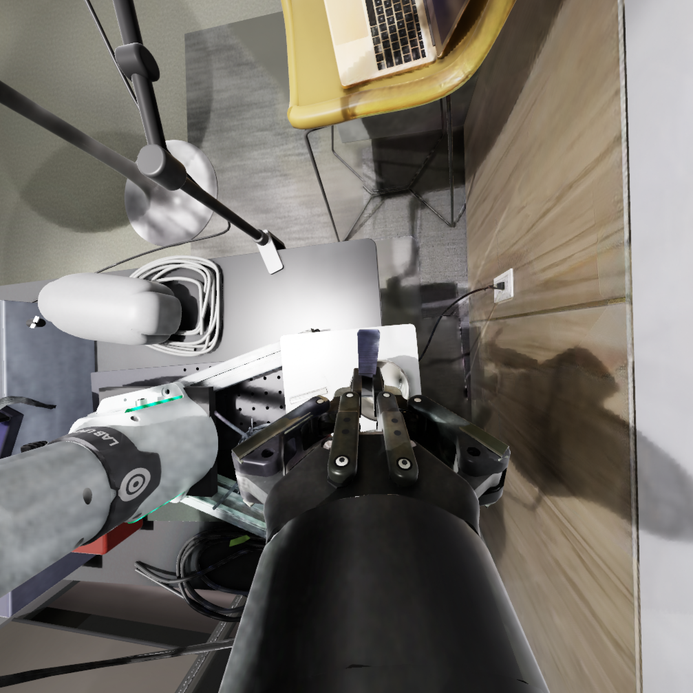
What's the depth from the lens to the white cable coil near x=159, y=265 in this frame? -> 498 millimeters
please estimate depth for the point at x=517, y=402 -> 727 millimeters
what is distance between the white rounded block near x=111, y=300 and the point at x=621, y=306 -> 761 millimeters
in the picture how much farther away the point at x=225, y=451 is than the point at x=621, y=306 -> 122 millimeters
